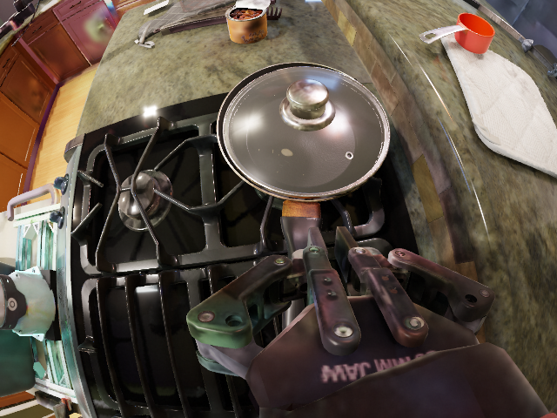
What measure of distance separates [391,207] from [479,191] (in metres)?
0.172

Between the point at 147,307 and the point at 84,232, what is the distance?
0.149m

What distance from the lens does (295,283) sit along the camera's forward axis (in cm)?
11.7

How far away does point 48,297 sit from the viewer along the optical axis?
1.218ft

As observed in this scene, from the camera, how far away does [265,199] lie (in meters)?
0.346

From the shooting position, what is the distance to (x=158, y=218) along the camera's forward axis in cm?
34.0

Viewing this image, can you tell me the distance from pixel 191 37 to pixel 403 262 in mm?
623

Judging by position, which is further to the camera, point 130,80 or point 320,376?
point 130,80

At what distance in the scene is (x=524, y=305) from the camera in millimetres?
137

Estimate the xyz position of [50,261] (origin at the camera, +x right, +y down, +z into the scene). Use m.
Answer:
(-0.590, 0.137, 0.450)

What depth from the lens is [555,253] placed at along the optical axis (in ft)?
0.484

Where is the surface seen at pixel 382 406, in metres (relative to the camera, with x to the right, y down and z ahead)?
(0.017, 0.032, 0.029)

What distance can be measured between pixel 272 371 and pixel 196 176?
337 mm

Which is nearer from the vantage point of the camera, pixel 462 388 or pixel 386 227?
pixel 462 388

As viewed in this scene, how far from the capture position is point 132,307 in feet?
0.852

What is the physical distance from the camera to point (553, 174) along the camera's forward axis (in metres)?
0.165

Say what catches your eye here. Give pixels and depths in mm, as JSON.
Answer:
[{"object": "grate", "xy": [165, 411], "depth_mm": 234}, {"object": "glass lid", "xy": [296, 131], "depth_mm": 244}, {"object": "white pot holder", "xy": [502, 122], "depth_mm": 179}, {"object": "red measuring cup", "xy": [479, 36], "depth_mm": 180}]

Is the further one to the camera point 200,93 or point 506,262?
point 200,93
